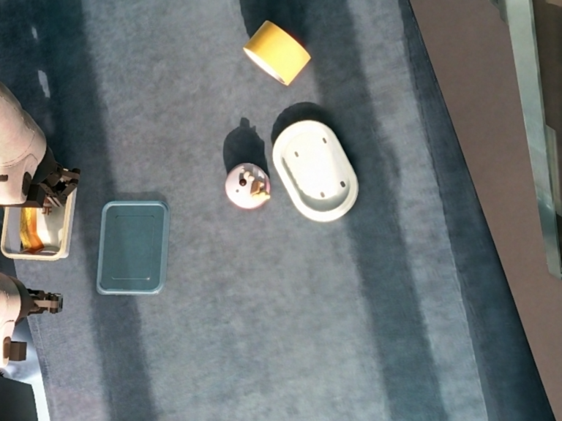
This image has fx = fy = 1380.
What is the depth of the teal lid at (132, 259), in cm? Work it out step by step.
True span ≈ 14.7 cm
Edge pixels: (130, 294), (136, 201)
Apparent span = √((136 - 130)² + (294 - 201)²) = 93 px
Distance = focal length × true span / apparent span = 1380 × 14.7 / 93 = 218.1 cm
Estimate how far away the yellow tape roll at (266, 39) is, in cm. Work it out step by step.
True span ≈ 8.9 cm
Edge pixels: (254, 33), (299, 71)
Apparent span = √((299 - 254)² + (71 - 33)²) = 59 px
Distance = focal length × true span / apparent span = 1380 × 8.9 / 59 = 208.2 cm
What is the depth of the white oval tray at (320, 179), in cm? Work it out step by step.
True span ≈ 16.3 cm
Edge pixels: (291, 124), (339, 217)
Apparent span = √((339 - 291)² + (217 - 124)²) = 105 px
Distance = focal length × true span / apparent span = 1380 × 16.3 / 105 = 214.2 cm
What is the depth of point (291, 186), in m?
2.072
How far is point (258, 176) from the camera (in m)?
2.070
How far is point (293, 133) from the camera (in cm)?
209.8
